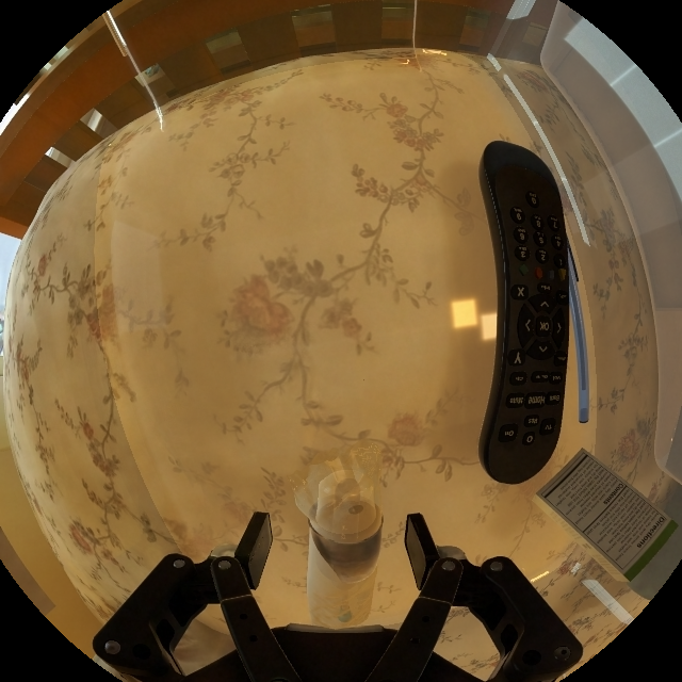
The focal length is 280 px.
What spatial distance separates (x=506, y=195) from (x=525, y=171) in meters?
0.028

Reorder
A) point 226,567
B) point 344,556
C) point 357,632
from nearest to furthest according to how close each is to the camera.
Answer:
point 357,632 → point 226,567 → point 344,556

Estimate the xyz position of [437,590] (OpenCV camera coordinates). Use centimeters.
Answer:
(3.2, 8.4, 6.3)

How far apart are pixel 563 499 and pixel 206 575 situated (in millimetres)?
197

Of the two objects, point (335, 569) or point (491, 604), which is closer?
point (491, 604)

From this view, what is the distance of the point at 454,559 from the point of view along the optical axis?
0.078 metres

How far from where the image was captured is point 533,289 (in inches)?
4.38

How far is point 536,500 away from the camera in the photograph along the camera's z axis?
0.136 metres

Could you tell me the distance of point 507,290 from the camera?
0.114 metres

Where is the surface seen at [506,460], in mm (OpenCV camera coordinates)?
(87, 63, 119)

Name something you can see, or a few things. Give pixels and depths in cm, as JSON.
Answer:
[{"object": "small carton", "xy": [603, 510], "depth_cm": 9.1}, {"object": "black remote control", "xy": [536, 382], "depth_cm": 11.4}, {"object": "translucent cylinder", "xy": [352, 549], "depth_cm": 10.2}, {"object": "blue pen", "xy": [584, 396], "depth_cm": 13.2}]

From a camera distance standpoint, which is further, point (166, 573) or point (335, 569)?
point (335, 569)

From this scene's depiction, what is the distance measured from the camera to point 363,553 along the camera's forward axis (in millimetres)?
104

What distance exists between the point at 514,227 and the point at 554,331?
2.20 inches

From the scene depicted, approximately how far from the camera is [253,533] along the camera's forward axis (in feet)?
0.327

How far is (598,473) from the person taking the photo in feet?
0.356

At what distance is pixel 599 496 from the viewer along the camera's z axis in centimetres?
9.9

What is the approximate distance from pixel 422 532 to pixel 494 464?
0.051 m
